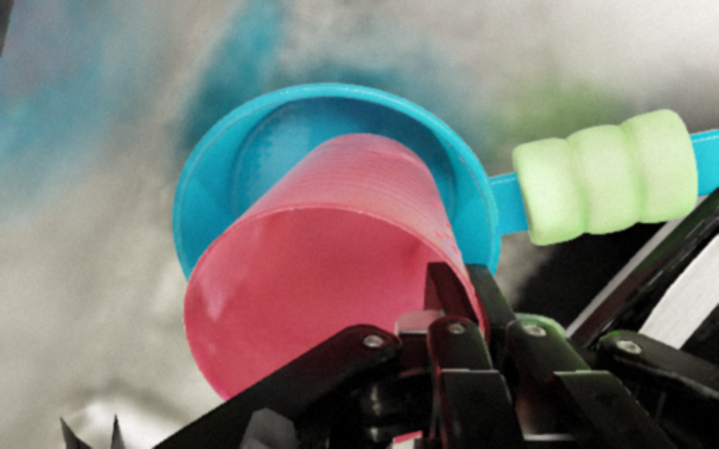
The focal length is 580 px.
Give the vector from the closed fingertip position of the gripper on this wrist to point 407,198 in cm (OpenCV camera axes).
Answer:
(-1.5, -2.7, -2.3)

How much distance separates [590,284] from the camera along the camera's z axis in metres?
0.259

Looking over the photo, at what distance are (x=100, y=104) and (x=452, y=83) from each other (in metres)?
0.128

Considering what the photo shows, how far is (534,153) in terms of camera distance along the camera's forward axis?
0.628 ft

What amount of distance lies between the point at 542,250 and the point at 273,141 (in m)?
0.126

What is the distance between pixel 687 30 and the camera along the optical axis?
0.208 meters

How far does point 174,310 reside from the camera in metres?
0.284

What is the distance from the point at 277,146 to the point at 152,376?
0.150 metres

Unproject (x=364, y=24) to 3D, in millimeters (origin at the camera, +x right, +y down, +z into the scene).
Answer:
(2, -76, 218)

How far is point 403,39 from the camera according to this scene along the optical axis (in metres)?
0.219

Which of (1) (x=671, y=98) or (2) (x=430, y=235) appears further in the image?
(1) (x=671, y=98)

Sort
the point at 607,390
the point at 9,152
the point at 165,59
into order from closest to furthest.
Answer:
the point at 607,390
the point at 9,152
the point at 165,59

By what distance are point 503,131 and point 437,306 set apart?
4.26 inches

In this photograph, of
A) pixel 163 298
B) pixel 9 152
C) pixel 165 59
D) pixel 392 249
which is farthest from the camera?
pixel 163 298

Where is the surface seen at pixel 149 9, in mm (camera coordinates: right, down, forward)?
(-57, -59, 157)

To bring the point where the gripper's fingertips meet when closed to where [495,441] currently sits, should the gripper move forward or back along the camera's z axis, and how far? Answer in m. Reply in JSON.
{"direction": "back", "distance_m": 0.086}

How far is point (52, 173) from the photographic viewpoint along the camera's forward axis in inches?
6.09

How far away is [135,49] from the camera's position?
162 millimetres

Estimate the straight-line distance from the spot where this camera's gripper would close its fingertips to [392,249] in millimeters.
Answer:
57

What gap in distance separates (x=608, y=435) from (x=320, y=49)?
0.176m

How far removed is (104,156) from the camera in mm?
181

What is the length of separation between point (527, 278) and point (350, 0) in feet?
0.464

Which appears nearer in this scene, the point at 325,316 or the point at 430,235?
the point at 430,235

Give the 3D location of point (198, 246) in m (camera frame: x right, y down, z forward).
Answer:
(-0.063, 0.009, 0.226)

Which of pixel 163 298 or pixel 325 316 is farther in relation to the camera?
pixel 163 298

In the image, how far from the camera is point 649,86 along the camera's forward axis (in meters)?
0.218

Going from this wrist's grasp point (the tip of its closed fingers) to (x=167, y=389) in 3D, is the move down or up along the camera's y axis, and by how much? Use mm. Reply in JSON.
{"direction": "down", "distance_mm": 67}
